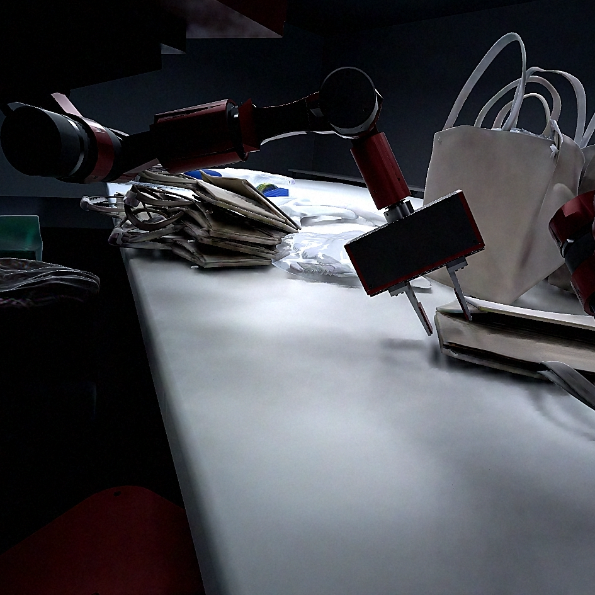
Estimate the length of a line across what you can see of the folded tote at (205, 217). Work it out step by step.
Actual size ≈ 30.8 cm
Edge pixels: (124, 205), (280, 228)
Apparent size = √((280 − 124)² + (228 − 205)²) = 158 px
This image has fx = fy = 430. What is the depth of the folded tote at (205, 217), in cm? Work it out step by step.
Depth = focal length × actual size ÷ apparent size = 430 × 30.8 ÷ 158 = 83.8 cm
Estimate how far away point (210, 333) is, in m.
0.541
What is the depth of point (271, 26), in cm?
29.3
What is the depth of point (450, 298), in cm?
82.1
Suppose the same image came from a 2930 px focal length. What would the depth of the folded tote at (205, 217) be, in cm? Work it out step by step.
Depth = focal length × actual size ÷ apparent size = 2930 × 30.8 ÷ 158 = 571.2 cm
